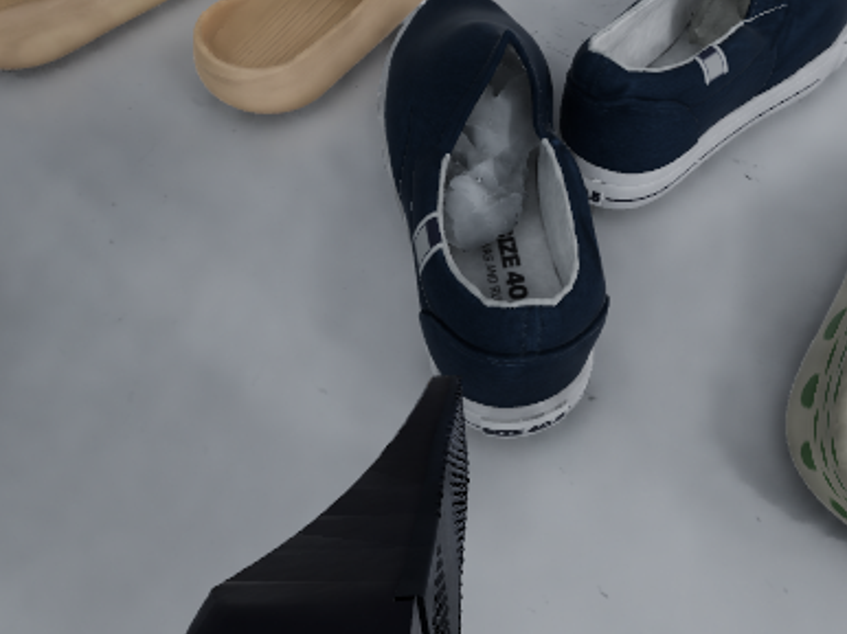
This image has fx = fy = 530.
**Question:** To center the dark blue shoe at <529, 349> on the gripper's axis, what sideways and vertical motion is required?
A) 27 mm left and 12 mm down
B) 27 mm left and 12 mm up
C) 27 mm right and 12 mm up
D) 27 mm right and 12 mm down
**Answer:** A) 27 mm left and 12 mm down

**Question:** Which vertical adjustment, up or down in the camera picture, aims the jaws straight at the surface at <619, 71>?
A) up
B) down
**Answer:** A) up

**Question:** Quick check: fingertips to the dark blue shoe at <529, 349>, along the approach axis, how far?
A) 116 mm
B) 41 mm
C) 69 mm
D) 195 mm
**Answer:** B) 41 mm

